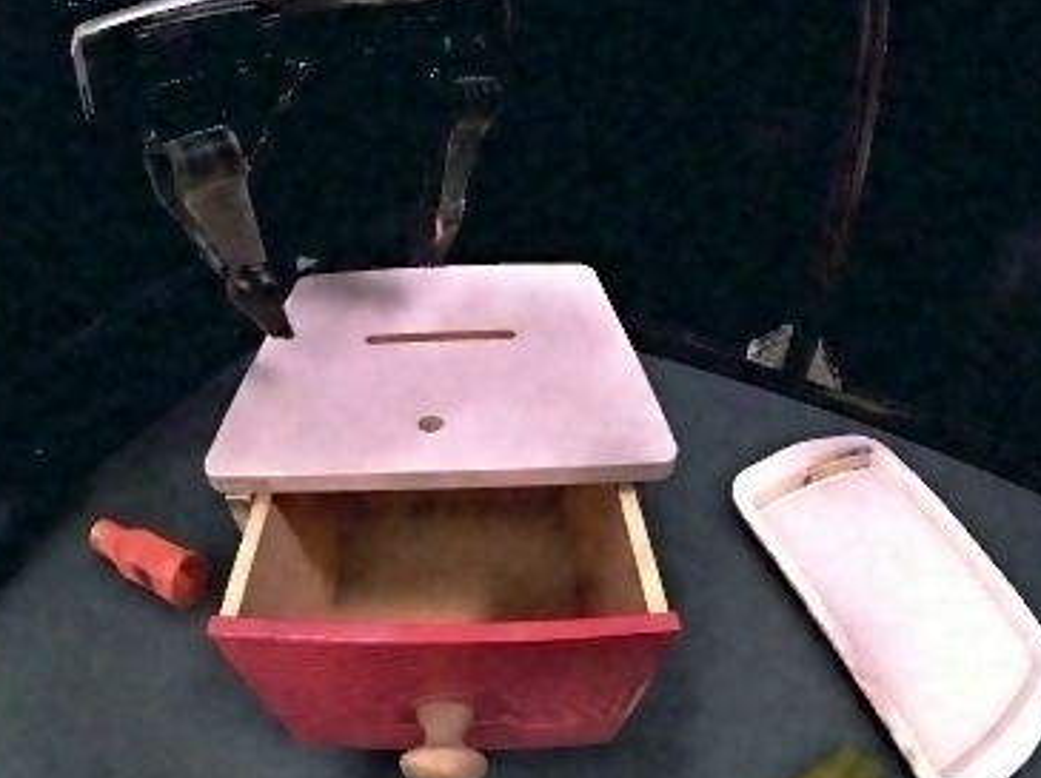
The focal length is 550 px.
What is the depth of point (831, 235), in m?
0.27
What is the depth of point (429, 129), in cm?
20.0
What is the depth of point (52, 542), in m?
0.27
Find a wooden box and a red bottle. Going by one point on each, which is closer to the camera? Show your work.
Wooden box: at (412, 457), depth ≈ 16.1 cm
Red bottle: at (135, 554), depth ≈ 23.7 cm
Depths: 16.1 < 23.7
Answer: wooden box
